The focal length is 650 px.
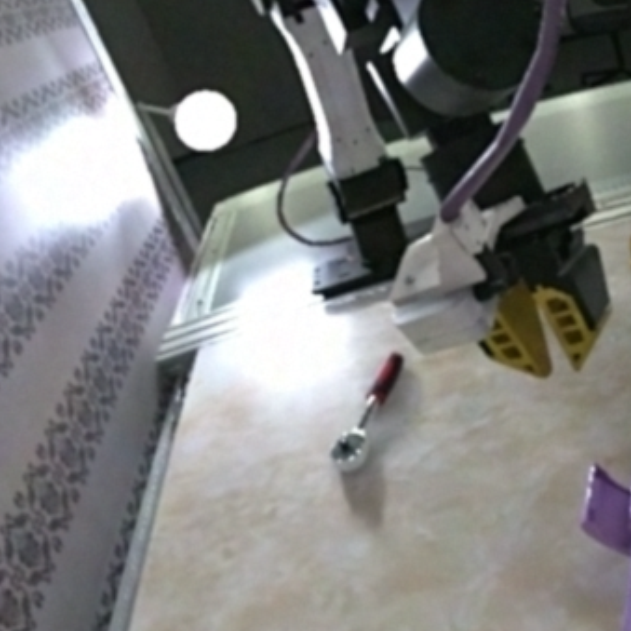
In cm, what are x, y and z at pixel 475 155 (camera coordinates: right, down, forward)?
(8.1, -8.2, 31.8)

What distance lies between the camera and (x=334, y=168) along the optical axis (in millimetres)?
681

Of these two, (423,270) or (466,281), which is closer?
(466,281)

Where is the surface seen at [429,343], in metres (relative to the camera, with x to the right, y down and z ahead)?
(0.052, 0.012, 0.297)

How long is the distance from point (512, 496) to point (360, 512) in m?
0.117

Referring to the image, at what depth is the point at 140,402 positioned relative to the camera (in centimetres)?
74.4

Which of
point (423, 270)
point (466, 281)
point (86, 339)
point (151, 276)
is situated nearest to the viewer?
point (466, 281)

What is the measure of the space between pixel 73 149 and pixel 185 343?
0.291 meters

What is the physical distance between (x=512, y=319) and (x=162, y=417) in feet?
1.790

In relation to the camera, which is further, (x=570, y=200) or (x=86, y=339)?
(x=86, y=339)

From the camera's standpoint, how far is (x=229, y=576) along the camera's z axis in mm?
465

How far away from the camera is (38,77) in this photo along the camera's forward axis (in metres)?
0.731

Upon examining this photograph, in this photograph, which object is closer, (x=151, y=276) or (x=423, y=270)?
(x=423, y=270)

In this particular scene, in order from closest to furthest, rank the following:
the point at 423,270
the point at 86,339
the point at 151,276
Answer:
the point at 423,270 → the point at 86,339 → the point at 151,276

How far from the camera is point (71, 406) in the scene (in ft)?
1.963

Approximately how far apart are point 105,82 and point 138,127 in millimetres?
103

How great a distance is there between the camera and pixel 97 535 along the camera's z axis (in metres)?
0.563

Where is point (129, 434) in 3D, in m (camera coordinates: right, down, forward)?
(-0.206, 0.130, 0.692)

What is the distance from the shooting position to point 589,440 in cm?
46.0

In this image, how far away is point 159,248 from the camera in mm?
960

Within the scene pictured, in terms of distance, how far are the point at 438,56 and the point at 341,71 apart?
1.258ft

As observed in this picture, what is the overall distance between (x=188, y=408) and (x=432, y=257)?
17.81 inches

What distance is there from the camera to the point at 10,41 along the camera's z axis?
68.3cm
